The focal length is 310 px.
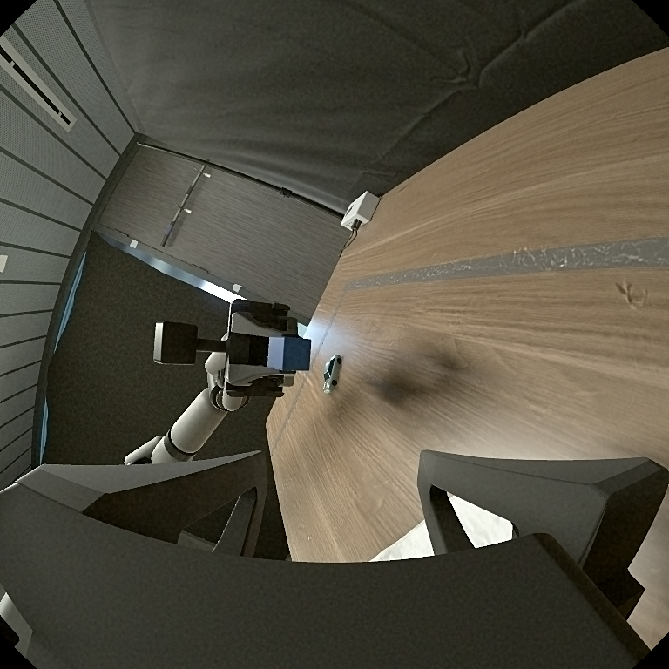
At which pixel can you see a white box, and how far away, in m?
(363,206), 0.751 m

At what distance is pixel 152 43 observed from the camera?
1.209 ft

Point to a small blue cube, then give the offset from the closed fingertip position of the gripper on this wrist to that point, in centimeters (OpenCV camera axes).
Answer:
(292, 350), offset (-3.5, -3.4, 13.3)

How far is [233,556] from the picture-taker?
21mm

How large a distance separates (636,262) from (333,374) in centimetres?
45.8

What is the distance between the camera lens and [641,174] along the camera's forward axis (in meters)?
0.125

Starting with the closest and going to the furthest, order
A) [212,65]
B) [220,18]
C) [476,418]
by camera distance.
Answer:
[476,418]
[220,18]
[212,65]

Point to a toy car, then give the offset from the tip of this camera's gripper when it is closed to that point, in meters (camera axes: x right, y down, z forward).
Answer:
(334, 362), offset (-0.004, 0.003, 0.438)

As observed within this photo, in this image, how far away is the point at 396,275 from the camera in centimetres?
47.8

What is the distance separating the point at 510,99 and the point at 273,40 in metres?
0.396

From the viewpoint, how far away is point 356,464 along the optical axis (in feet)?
1.159

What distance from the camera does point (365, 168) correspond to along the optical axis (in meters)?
0.669

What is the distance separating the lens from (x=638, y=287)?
125 mm

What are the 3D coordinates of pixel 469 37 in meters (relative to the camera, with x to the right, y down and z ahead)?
(0.171, -0.375, 0.231)

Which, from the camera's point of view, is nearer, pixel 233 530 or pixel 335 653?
pixel 335 653

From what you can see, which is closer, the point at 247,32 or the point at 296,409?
the point at 247,32

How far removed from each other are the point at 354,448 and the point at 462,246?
282 millimetres

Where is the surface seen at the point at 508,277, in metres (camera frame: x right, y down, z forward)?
(0.159, -0.052, 0.248)

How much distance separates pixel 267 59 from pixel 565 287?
595 mm

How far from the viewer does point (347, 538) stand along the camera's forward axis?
0.295 metres
